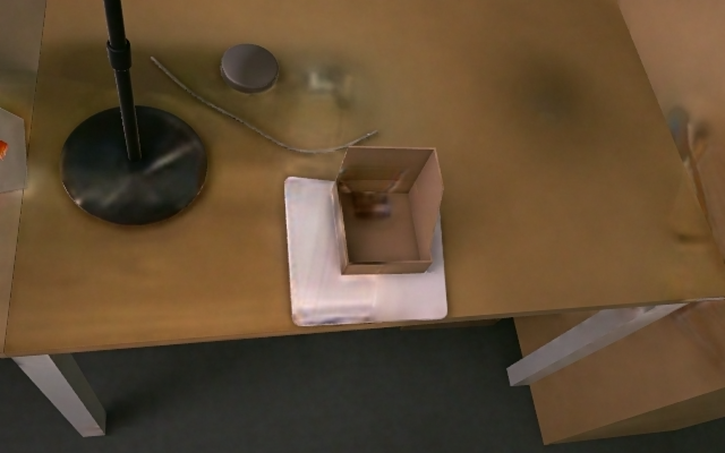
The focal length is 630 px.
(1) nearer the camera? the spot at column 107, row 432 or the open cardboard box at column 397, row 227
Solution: the open cardboard box at column 397, row 227
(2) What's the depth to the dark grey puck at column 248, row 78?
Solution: 104.1 centimetres
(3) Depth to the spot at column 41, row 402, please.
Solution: 145.8 centimetres
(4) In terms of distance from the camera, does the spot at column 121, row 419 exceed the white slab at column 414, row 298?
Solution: yep
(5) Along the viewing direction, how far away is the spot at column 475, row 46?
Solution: 123.1 centimetres
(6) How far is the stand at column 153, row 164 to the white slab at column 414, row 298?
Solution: 43.1 centimetres
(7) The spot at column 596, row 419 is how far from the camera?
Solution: 147.8 centimetres
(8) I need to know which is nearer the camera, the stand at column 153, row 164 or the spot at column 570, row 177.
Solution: the stand at column 153, row 164
